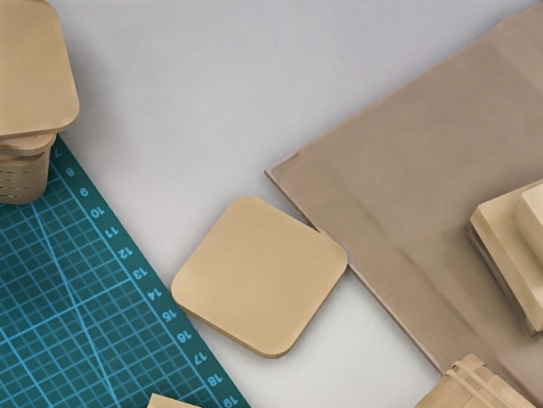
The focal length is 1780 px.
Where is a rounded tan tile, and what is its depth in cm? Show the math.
Location: (242, 287)
Edge pixels: (201, 242), (317, 310)
Apparent size = sqrt((317 - 201)**2 + (310 - 242)**2) = 134 px
Physical size ~ 5.0 cm
Distance = focal length * physical size / apparent size = 1780 * 5.0 / 134 = 66.4 cm
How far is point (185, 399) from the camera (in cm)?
62.4
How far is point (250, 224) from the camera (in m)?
0.662
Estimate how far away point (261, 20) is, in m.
0.715
